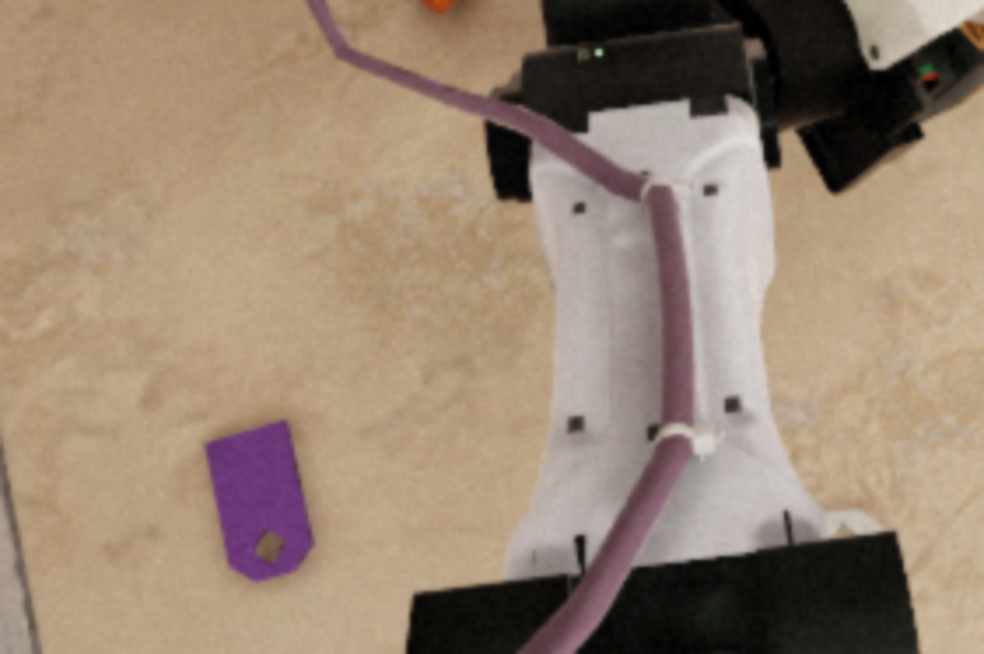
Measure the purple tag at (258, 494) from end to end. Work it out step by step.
Real size ≈ 6.3 cm
Edges: (244, 430), (276, 576)
Apparent size = √((276 - 244)² + (576 - 430)²) = 149 px
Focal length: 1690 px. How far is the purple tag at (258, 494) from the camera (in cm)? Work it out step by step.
Distance from the camera = focal length × real size / apparent size = 1690 × 6.3 / 149 = 71.5 cm
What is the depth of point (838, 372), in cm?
72.1
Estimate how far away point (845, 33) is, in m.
0.603
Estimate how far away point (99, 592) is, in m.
0.715
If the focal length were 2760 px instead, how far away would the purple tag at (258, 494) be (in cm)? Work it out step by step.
Distance from the camera = focal length × real size / apparent size = 2760 × 6.3 / 149 = 116.7 cm
